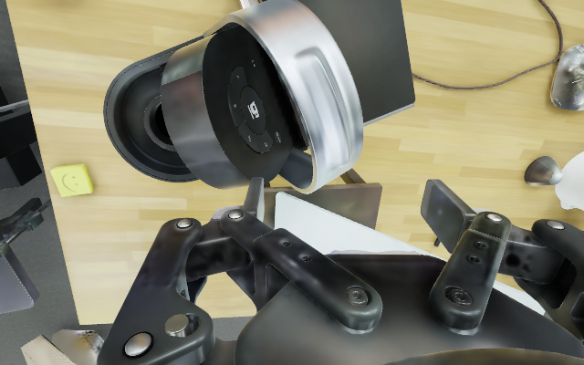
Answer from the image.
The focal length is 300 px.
depth gap the dark knob at 542,176 vs the black coffee machine at 200,86: 0.529 m
depth reading for the smiley face block at 72,177: 0.529 m
lens-to-point 276,129 distance: 0.249 m
true distance the dark knob at 542,176 to the black coffee machine at 200,86: 0.830 m
